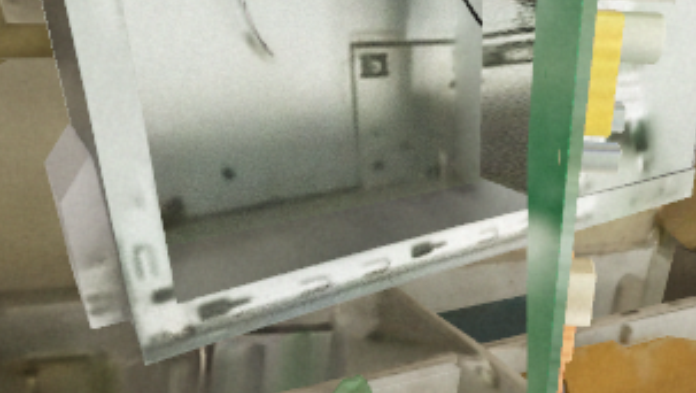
From where this photo was taken, how far away is the surface at x=694, y=65? -> 35.5 cm
Please report the distance between the lens and the surface at x=161, y=152. -> 34.8 cm
Depth ordering question: the surface at x=398, y=88 in front of the surface at x=628, y=334 relative to the camera? Reply YES or NO. -> YES
From where this photo was taken, how far away is the surface at x=623, y=338? -> 84.3 cm
depth of the surface at x=334, y=111 -> 38.1 cm
So how far away from us is the surface at x=88, y=171 in this picture? -> 24.9 cm
